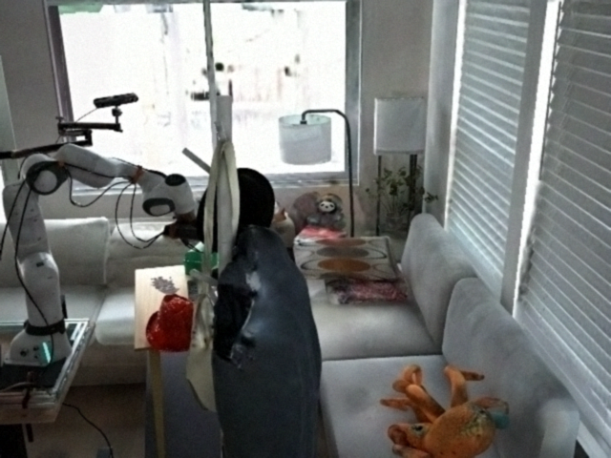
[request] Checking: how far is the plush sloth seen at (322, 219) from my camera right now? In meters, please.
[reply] Its depth is about 3.97 meters.
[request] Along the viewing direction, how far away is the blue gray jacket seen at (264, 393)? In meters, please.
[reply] It's about 1.70 meters away.
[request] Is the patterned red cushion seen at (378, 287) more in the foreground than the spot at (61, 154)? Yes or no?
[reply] No
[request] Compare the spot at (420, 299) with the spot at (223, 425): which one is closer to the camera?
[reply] The spot at (223, 425) is closer to the camera.
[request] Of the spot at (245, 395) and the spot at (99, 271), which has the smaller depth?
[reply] The spot at (245, 395) is closest.
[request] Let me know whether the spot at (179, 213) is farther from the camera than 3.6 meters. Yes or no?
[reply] No
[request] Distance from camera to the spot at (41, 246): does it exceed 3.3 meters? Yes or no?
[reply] No
